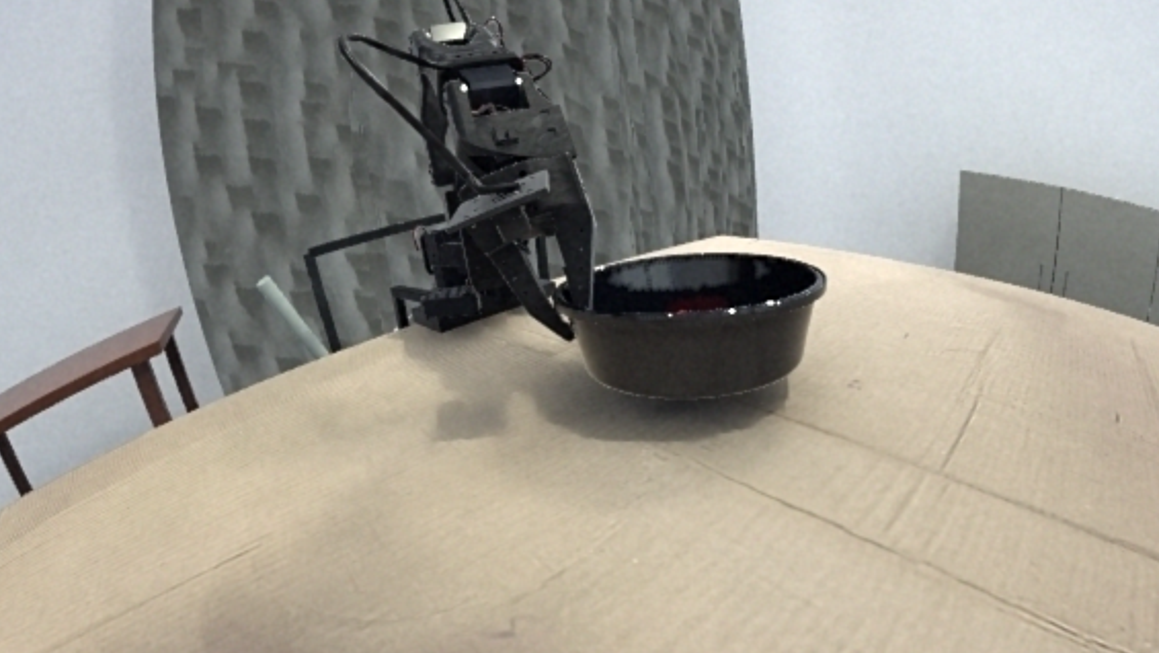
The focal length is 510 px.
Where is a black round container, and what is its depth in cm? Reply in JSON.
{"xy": [645, 333], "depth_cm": 21.2}
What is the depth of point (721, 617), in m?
0.141
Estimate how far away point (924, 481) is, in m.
0.182
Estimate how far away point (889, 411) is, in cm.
23.4
